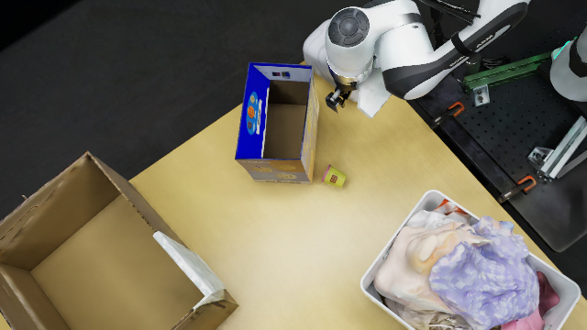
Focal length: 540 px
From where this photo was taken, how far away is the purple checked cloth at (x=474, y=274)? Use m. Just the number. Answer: 1.12
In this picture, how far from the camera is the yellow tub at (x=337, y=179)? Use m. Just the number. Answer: 1.40
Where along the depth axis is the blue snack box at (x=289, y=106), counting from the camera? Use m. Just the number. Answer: 1.53
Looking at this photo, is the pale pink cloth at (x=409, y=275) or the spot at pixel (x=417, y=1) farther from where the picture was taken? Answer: spot at pixel (x=417, y=1)
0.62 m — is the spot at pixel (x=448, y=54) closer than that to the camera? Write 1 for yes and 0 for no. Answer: 0
